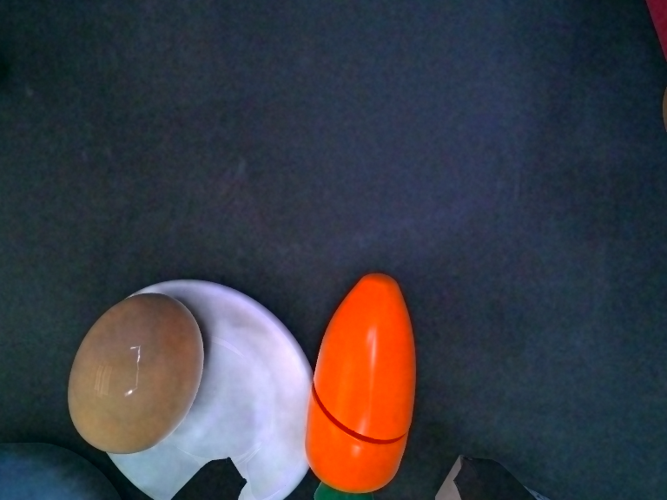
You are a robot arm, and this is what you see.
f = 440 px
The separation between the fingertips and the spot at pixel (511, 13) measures 140 millimeters.
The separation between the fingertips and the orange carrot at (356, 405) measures 23 millimeters.
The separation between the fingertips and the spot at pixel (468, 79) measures 121 millimeters.
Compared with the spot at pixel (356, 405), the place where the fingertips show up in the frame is lower.
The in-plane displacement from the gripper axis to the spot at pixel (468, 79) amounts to 40 millimeters right and 88 millimeters up.
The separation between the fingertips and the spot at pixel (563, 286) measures 92 millimeters.
